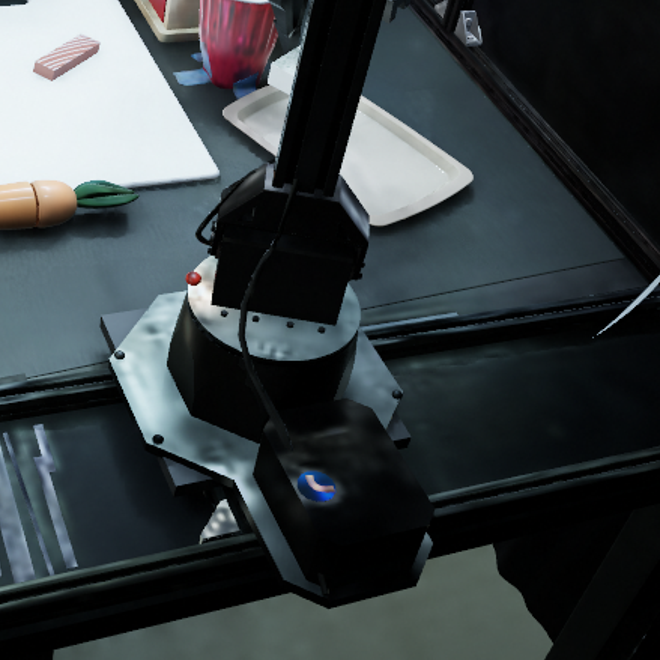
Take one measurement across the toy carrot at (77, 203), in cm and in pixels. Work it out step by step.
Actual span: about 8.0 cm
Edge pixels: (36, 203), (127, 203)
Span in the image = 127 - 36 = 91 px
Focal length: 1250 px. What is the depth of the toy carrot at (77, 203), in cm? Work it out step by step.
Depth = focal length * actual span / span in the image = 1250 * 8.0 / 91 = 109.9 cm
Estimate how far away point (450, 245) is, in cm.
112.9
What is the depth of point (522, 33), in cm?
128.9
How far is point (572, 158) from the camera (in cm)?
122.9
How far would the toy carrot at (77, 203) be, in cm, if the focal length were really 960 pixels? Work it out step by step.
Depth = focal length * actual span / span in the image = 960 * 8.0 / 91 = 84.4 cm
